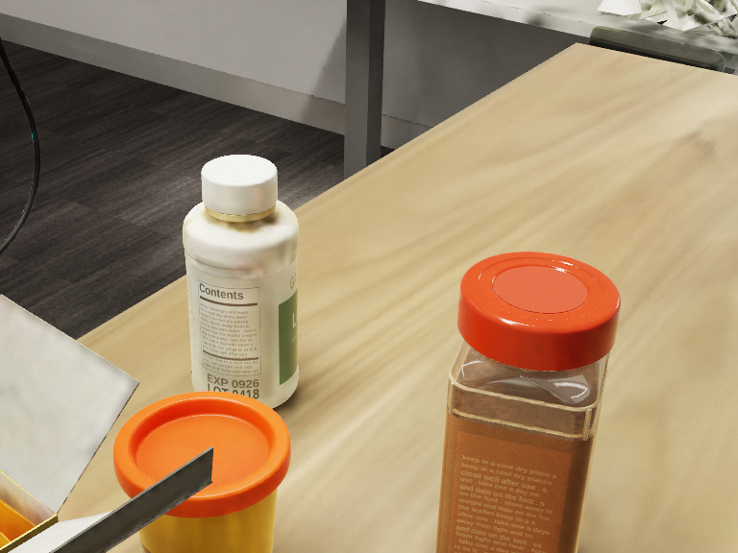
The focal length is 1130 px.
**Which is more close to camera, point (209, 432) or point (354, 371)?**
point (209, 432)

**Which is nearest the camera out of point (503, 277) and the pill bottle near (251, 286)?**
point (503, 277)

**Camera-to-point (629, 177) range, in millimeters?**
~640 mm

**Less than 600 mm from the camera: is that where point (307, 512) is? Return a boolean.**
true

